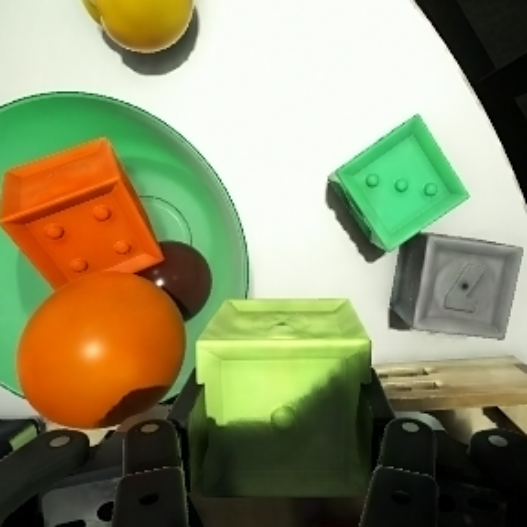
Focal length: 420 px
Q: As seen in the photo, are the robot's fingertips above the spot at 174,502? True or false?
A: True.
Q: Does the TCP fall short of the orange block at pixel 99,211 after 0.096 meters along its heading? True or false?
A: False.
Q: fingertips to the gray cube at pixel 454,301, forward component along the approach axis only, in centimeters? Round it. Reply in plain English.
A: Only counting the approach direction, the gray cube at pixel 454,301 is forward of the fingertip plane by 9 centimeters.
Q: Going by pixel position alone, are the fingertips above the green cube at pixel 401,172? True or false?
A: False.
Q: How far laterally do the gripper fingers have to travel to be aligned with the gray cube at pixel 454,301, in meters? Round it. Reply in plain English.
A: Centering the tool tip on the gray cube at pixel 454,301 calls for a sideways translation of 0.09 meters to the right.
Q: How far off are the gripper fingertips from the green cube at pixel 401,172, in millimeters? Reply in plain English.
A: The green cube at pixel 401,172 is located 137 millimeters from the end effector's fingertips.
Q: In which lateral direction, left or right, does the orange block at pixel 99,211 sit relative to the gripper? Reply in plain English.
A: With the gripper as reference, the orange block at pixel 99,211 sits to the left.
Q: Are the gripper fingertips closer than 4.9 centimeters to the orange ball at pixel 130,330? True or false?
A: False.
